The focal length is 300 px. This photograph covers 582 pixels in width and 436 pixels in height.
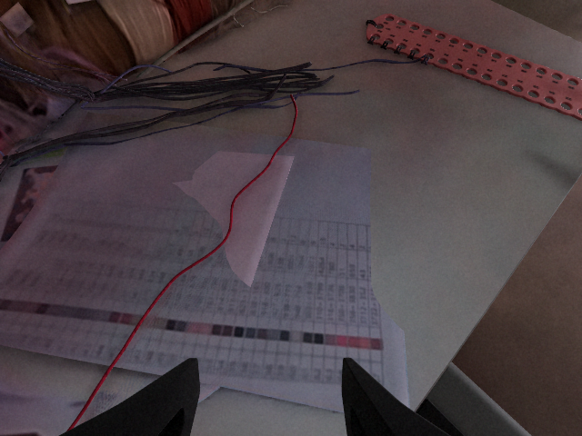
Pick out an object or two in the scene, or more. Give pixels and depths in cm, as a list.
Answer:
- pink thread organizer [446,53]: 33.0 cm
- thread rack [177,48]: 31.4 cm
- white paper list [323,215]: 24.3 cm

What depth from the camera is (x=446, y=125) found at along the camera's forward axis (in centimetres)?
28.8

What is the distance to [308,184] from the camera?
0.840 feet

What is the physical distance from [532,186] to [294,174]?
0.676 feet

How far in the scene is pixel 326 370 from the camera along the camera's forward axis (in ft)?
0.633

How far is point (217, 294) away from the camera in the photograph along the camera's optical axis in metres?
0.213

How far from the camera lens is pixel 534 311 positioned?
110.5 centimetres

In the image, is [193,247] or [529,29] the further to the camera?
[529,29]

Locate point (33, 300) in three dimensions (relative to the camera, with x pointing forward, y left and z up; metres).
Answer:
(0.199, 0.171, -0.055)

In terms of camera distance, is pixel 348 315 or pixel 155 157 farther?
pixel 155 157

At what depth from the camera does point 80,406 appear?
7.20 inches

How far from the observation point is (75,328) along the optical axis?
0.193 metres

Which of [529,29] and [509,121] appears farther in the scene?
[529,29]

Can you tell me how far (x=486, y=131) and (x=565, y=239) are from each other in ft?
4.416

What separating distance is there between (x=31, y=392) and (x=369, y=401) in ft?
0.728

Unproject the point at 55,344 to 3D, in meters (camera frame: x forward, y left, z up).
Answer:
(0.186, 0.146, -0.079)

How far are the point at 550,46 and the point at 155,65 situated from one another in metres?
0.437

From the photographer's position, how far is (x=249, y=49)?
0.335 metres
